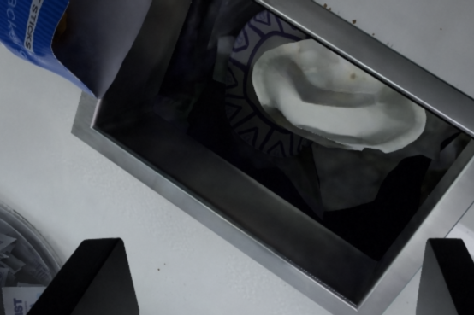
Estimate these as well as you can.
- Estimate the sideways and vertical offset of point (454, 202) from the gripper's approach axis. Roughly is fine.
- The sideways and vertical offset from the gripper's axis to point (454, 202) is 10 cm to the right and 9 cm down.
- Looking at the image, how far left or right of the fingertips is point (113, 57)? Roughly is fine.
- In the left-right direction, point (113, 57) is displaced from the claw by 13 cm to the left.
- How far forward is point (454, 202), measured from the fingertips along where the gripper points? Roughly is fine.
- In the gripper's forward direction, the gap from the tips to point (454, 202) measures 18 cm.
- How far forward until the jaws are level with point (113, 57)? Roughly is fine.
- Along the gripper's pointing direction, point (113, 57) lies ahead of the fingertips by 26 cm.
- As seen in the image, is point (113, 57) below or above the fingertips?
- In the image, point (113, 57) is above the fingertips.
